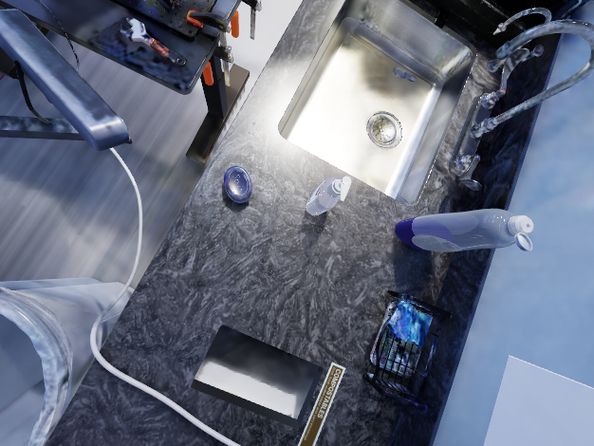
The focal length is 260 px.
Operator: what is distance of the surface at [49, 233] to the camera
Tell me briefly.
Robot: Somewhere near 119.6 centimeters.
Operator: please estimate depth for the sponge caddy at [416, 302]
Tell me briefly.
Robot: 51.6 centimeters.
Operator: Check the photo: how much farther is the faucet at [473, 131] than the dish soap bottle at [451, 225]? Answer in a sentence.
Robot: I'd say 21.0 centimeters.
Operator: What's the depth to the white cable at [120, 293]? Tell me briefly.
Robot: Approximately 58.5 centimeters.
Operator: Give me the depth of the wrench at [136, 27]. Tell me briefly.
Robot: Around 62.8 centimeters.
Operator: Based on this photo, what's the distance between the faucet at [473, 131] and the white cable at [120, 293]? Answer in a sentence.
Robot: My estimate is 93.7 centimeters.
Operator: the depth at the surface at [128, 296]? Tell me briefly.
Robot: Looks like 111.9 centimeters.
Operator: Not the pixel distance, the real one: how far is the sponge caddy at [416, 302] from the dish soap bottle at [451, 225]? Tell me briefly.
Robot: Straight line: 16.7 centimeters.
